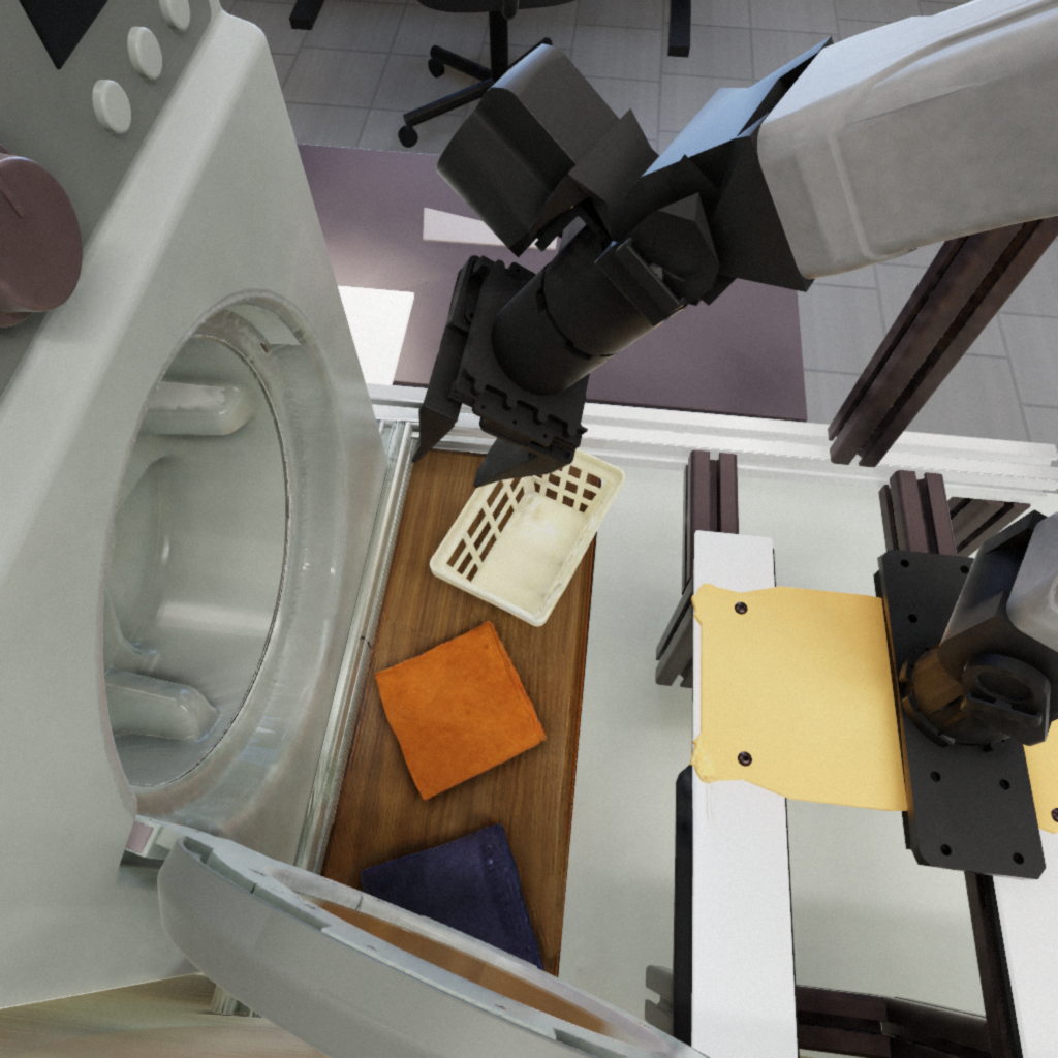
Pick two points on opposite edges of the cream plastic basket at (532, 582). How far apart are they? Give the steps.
Actual size ~ 10.1 cm
Opposite edges: (474, 492), (583, 553)
Size in the image = sqrt((583 - 474)**2 + (553 - 492)**2) = 125 px
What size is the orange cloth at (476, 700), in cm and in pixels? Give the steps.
Actual size ~ 10.2 cm
Opposite edges: (396, 738), (520, 680)
Size in the image = sqrt((520 - 396)**2 + (738 - 680)**2) = 137 px
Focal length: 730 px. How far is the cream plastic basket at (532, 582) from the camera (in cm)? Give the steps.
Distance = focal length * actual size / size in the image = 730 * 10.1 / 125 = 59.0 cm
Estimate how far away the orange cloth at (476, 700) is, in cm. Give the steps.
Distance = focal length * actual size / size in the image = 730 * 10.2 / 137 = 54.4 cm
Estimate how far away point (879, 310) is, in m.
1.931
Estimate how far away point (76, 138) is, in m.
0.233
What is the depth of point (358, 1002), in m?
0.188
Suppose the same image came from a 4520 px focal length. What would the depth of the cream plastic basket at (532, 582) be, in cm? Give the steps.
Distance = focal length * actual size / size in the image = 4520 * 10.1 / 125 = 365.2 cm
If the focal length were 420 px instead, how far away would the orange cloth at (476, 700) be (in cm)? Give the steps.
Distance = focal length * actual size / size in the image = 420 * 10.2 / 137 = 31.3 cm
